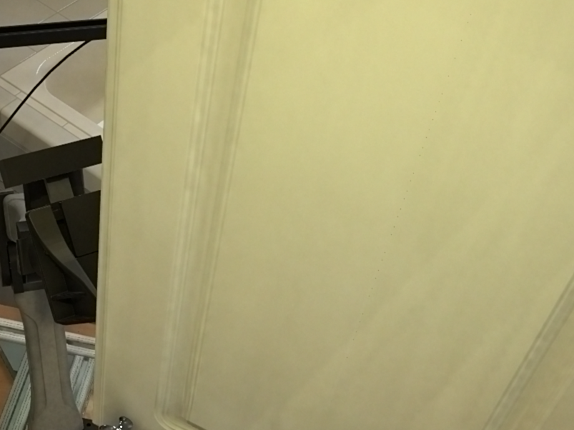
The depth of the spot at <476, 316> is 59.3cm.
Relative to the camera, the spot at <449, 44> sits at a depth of 48.2cm.
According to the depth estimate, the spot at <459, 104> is 50.1cm from the camera.
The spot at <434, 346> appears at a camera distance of 62.6cm.
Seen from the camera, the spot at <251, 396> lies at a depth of 74.8cm.
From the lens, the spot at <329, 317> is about 65.1cm away.
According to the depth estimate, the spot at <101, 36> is 148.6cm from the camera.
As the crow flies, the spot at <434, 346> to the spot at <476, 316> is 4.4cm.
